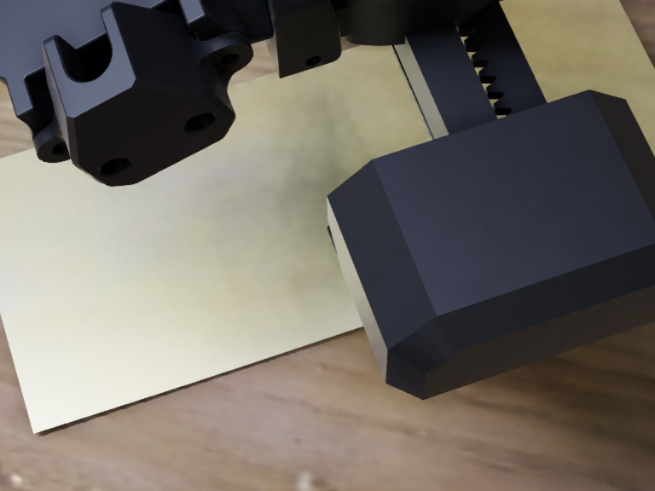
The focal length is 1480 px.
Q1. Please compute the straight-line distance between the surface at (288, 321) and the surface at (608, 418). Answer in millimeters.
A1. 86 mm

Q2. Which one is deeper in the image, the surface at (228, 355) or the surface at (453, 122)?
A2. the surface at (228, 355)

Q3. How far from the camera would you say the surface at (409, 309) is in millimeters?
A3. 266 mm

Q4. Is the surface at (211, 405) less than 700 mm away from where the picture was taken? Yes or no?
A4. yes

